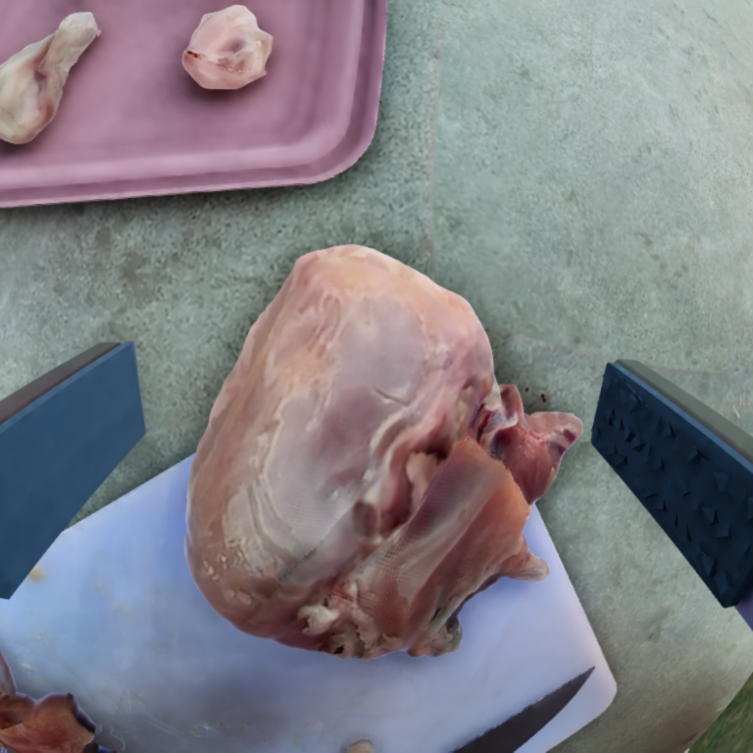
offset from gripper axis to the kitchen knife at (x=497, y=735): 5 cm right and 15 cm down.
TCP line-up move for pixel (x=194, y=121): 5 cm left and 7 cm up.
shift to point the gripper at pixel (x=549, y=297): 6 cm right and 1 cm up.
axial distance tip to the kitchen knife at (x=497, y=735): 1 cm.
